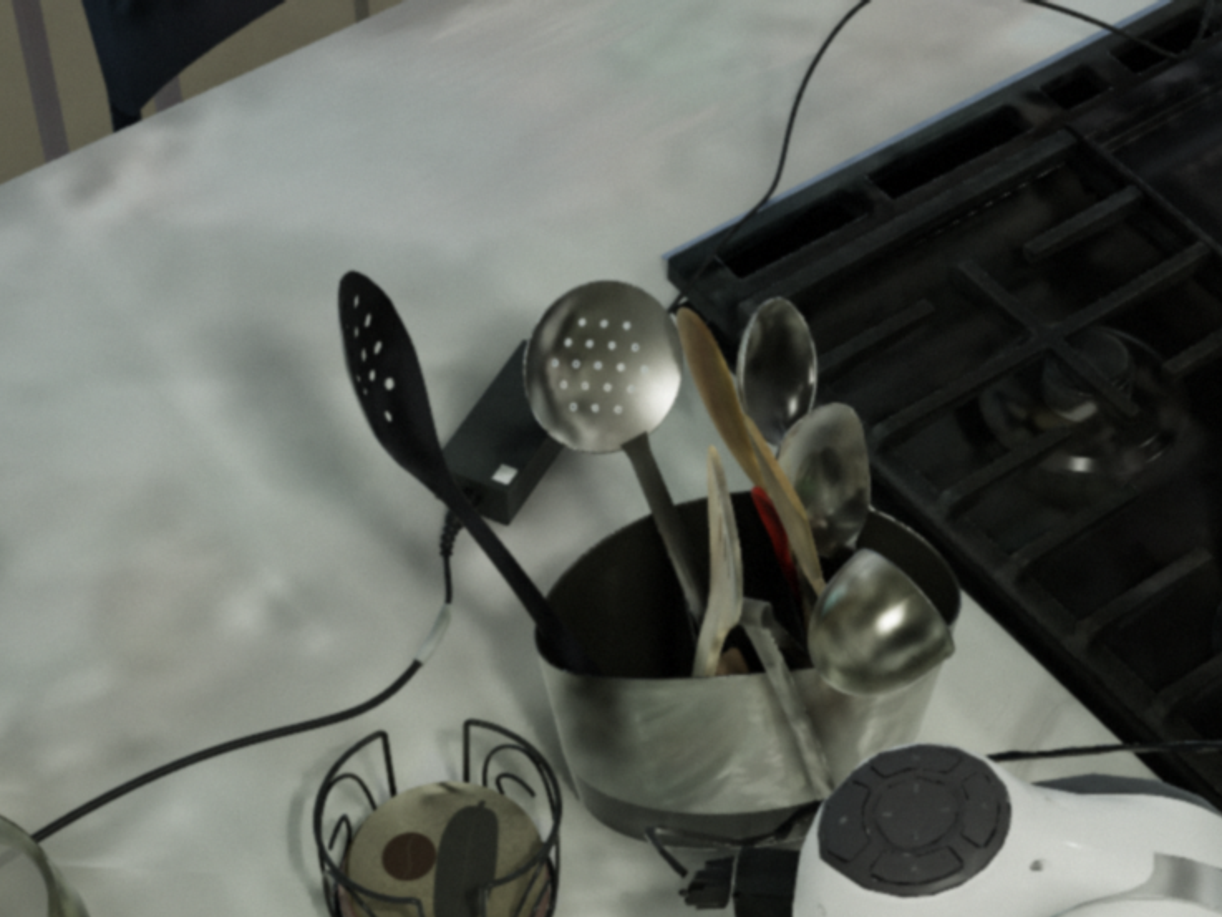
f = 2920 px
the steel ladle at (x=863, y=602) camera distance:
1.29 m.
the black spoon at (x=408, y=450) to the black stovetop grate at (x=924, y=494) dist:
0.38 m.
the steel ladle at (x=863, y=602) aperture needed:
0.06 m.
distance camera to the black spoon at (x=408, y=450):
1.37 m.
